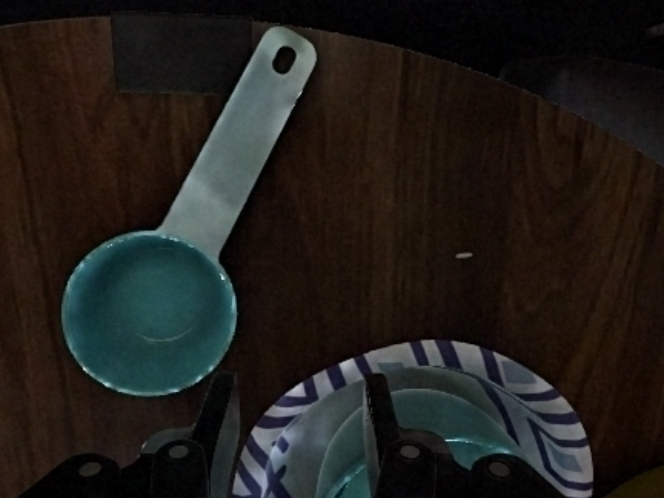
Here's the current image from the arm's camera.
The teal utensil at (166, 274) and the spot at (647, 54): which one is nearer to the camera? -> the teal utensil at (166, 274)
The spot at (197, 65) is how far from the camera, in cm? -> 20.4 centimetres
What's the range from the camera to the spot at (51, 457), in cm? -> 25.3 centimetres
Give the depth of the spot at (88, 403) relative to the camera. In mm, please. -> 247 millimetres
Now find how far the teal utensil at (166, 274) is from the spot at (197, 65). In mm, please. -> 83 millimetres
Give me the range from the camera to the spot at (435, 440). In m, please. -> 0.143 metres
